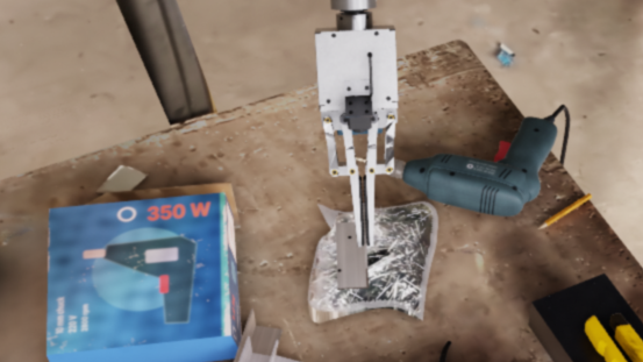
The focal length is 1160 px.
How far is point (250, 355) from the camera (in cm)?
127.6
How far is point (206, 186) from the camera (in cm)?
144.5
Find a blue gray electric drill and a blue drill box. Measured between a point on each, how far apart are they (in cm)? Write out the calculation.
Blue gray electric drill: at (470, 182), depth: about 139.9 cm
Blue drill box: at (124, 254), depth: about 130.8 cm
Difference across the image: about 40.2 cm
Depth difference = 139.9 - 130.8 = 9.1 cm
Total distance = sqrt(difference across the image^2 + depth difference^2) = sqrt(40.2^2 + 9.1^2) = 41.2 cm
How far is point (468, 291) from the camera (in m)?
1.349
